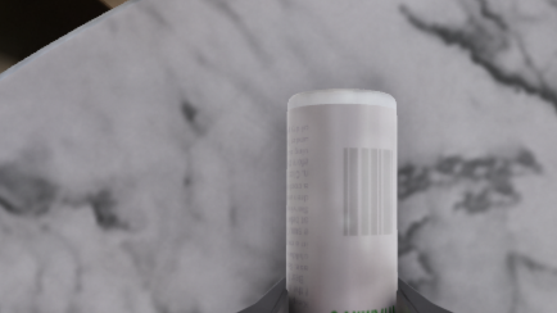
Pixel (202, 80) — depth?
Approximately 7 inches

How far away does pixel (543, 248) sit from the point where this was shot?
Approximately 7 inches

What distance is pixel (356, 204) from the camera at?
Approximately 5 inches

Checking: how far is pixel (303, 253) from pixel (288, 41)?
Approximately 3 inches

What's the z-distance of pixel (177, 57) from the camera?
Approximately 7 inches

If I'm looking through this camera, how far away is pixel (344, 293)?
Approximately 5 inches

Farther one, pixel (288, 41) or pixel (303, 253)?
Pixel (288, 41)

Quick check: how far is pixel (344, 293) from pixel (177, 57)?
Approximately 4 inches

